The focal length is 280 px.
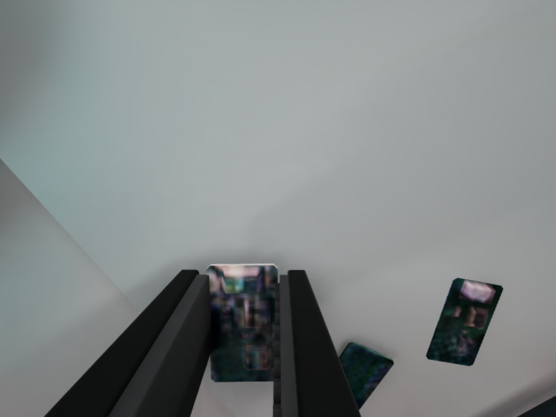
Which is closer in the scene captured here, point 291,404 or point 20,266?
point 291,404

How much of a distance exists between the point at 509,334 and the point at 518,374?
0.018m

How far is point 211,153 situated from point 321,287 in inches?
2.20

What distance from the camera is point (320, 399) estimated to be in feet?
0.111

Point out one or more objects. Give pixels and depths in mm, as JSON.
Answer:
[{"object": "small green board", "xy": [466, 296], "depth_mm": 92}]

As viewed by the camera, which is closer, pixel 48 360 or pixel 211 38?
pixel 211 38

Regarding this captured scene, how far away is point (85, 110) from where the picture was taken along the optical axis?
0.081 meters

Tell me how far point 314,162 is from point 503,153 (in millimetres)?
57

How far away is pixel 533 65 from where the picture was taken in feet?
0.258

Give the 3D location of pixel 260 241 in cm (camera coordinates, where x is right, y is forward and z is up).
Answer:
(-0.6, 9.0, -1.1)

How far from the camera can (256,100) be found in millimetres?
80

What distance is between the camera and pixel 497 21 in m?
0.076

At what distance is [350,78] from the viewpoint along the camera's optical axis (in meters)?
0.079

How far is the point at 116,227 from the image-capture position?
0.089 m

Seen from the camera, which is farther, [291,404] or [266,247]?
[266,247]

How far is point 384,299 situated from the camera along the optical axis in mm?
94

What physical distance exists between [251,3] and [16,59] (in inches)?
2.66

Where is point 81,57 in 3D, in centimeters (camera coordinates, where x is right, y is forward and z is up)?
(-5.5, 7.8, 4.2)
